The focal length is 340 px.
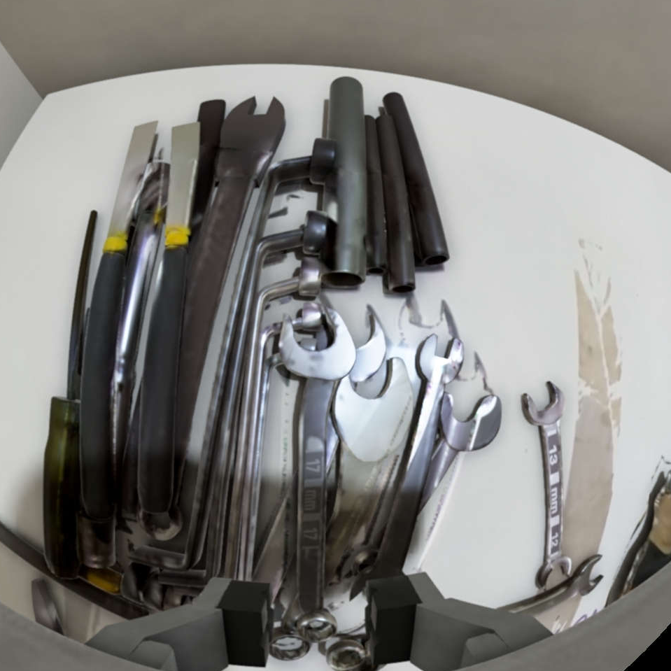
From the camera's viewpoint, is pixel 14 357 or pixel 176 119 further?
pixel 176 119

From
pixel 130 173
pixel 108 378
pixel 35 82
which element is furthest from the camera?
pixel 35 82

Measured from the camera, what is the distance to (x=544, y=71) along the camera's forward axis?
21.0 centimetres

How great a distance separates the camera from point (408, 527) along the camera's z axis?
16.2 centimetres

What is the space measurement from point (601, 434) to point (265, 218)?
269 millimetres

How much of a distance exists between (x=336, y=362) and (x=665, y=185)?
1.448 ft

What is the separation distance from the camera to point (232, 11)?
18.5 centimetres

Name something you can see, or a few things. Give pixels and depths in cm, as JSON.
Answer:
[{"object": "olive screwdriver", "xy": [54, 524], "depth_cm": 13.0}, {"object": "grey combination spanner", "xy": [316, 401], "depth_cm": 16.7}, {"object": "smallest offset spanner", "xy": [273, 360], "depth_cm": 17.6}, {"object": "small box spanner", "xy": [394, 225], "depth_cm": 19.0}, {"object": "scraper", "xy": [171, 276], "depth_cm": 16.3}]

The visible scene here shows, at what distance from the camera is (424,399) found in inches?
7.10

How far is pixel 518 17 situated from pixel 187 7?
281 mm

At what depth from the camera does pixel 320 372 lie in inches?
6.59

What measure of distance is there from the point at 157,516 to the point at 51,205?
0.25 m

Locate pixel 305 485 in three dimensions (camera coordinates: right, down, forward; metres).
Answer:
(-0.013, 0.075, 0.160)

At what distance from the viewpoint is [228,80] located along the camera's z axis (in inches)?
9.01

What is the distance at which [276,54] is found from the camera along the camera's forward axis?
0.23 metres

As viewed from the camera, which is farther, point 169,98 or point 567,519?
point 169,98

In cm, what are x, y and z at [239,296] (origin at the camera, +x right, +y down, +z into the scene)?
(-4.9, -2.0, 16.9)

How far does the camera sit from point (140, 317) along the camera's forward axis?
17.6 cm
